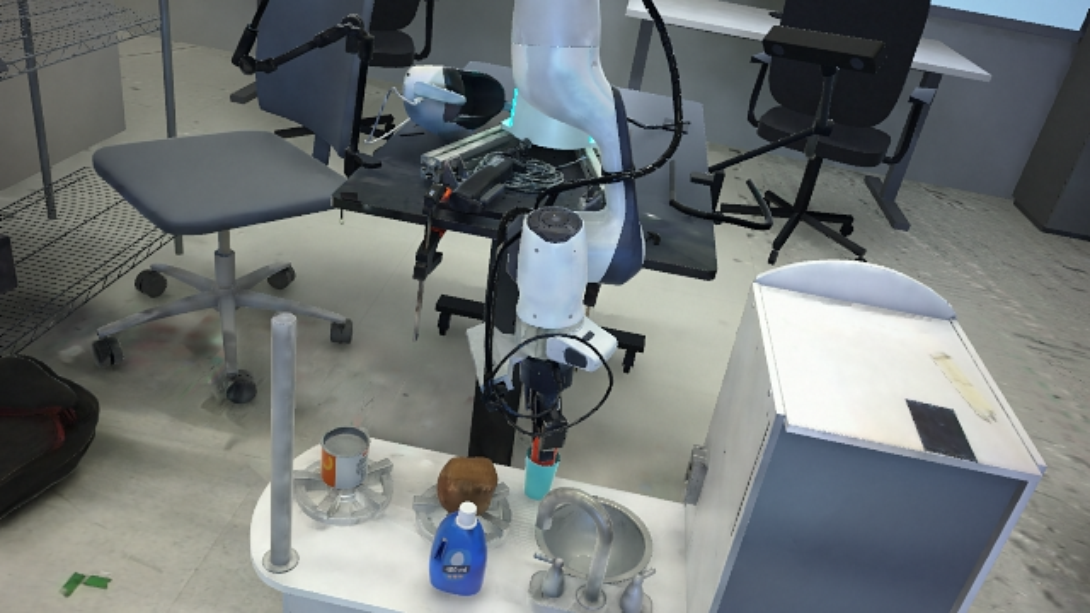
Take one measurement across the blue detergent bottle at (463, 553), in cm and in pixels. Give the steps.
Physical span ≈ 6.7 cm
Edge pixels: (431, 553), (486, 553)
Span in the image = 486 − 431 = 55 px
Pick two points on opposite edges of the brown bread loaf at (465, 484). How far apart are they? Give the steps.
Physical span ≈ 7.6 cm
Edge pixels: (437, 483), (495, 487)
Span in the image = √((495 − 437)² + (487 − 483)²) = 58 px
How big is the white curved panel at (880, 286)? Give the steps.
Physical span ≈ 20.3 cm
Edge pixels: (778, 267), (943, 298)
Span in the image = √((943 − 778)² + (298 − 267)²) = 168 px
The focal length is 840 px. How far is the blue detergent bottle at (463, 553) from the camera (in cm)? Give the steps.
Depth = focal length × physical span / span in the image = 840 × 6.7 / 55 = 102.3 cm
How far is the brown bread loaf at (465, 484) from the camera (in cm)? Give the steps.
Depth = focal length × physical span / span in the image = 840 × 7.6 / 58 = 110.1 cm
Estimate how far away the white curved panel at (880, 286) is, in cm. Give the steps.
Depth = focal length × physical span / span in the image = 840 × 20.3 / 168 = 101.5 cm
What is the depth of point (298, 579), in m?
1.02
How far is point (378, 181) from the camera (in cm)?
135.3
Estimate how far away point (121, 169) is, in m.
1.92
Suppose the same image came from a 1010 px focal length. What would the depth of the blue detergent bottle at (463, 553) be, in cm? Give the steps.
Depth = focal length × physical span / span in the image = 1010 × 6.7 / 55 = 123.0 cm
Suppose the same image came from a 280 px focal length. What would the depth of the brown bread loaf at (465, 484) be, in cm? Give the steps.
Depth = focal length × physical span / span in the image = 280 × 7.6 / 58 = 36.7 cm
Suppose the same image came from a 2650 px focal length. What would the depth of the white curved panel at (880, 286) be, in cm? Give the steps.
Depth = focal length × physical span / span in the image = 2650 × 20.3 / 168 = 320.2 cm
